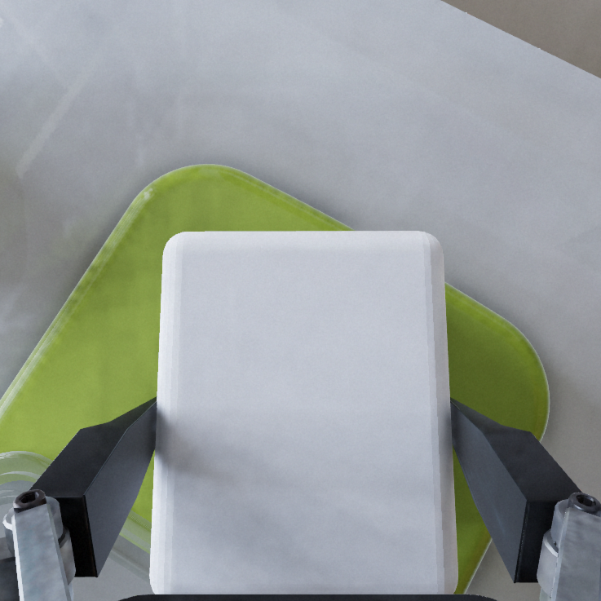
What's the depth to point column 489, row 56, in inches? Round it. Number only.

11

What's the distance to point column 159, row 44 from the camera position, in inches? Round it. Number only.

11

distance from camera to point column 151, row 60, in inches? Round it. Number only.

11

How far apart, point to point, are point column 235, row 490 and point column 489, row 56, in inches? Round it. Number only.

11

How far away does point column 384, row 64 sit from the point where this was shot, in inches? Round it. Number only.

11

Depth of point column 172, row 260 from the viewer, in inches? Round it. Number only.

6

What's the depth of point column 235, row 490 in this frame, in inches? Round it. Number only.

5

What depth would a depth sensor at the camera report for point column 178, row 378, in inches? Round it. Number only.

5

